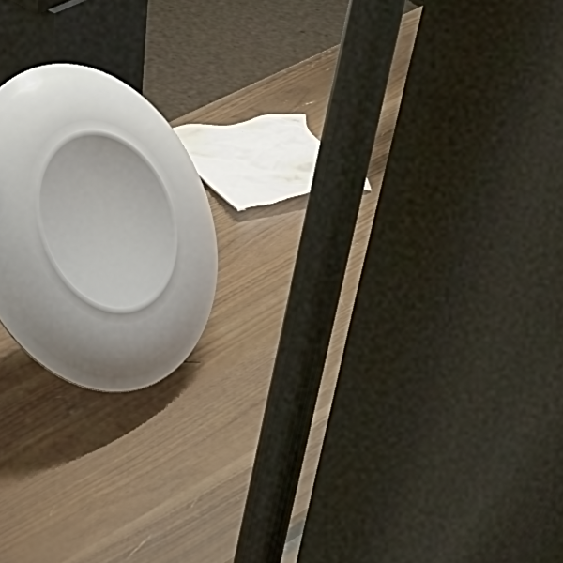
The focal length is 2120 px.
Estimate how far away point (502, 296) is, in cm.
89.0
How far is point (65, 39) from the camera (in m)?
2.24
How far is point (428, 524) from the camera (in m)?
0.96
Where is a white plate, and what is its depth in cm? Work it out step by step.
Position in the image: (112, 299)
Edges: (13, 78), (163, 378)
Apparent size = √((163 - 13)² + (378 - 78)²) = 335 px
Physical size ≈ 26.0 cm
Depth = focal length × physical size / apparent size = 2120 × 26.0 / 335 = 164.5 cm
